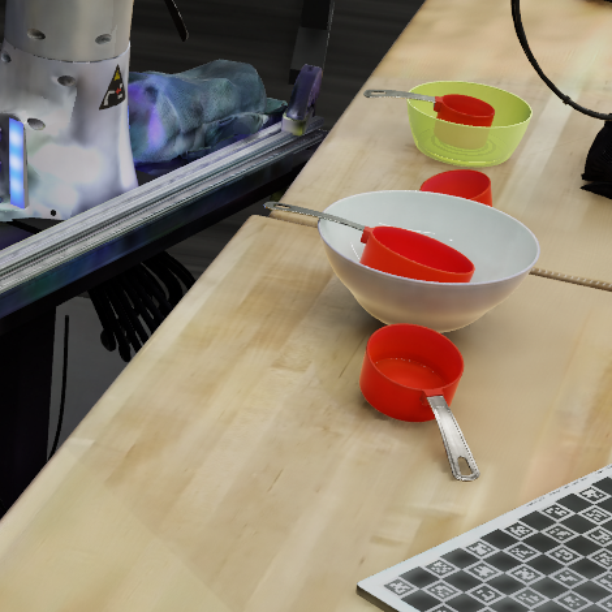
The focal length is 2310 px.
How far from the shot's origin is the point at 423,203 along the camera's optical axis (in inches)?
74.07

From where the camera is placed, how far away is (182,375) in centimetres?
171.2

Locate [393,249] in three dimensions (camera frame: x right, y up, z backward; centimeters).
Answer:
(7.0, 4.5, -184.6)

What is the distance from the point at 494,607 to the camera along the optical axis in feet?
4.788

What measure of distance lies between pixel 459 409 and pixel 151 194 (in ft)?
1.499

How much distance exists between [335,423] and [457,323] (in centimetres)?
16.3

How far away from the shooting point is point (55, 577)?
1.449 m

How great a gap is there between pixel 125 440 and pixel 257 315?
0.236 m

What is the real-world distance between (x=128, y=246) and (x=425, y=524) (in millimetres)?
564

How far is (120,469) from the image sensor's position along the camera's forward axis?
1578 mm

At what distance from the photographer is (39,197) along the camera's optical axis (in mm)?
2014

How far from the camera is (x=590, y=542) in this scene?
5.067 feet

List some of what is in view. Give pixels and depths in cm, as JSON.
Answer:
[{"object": "red cup-shaped container", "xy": [416, 262], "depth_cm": 176.6}]

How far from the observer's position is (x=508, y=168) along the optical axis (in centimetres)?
215.5

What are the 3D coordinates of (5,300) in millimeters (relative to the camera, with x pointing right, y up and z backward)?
(-245, 5, -1895)
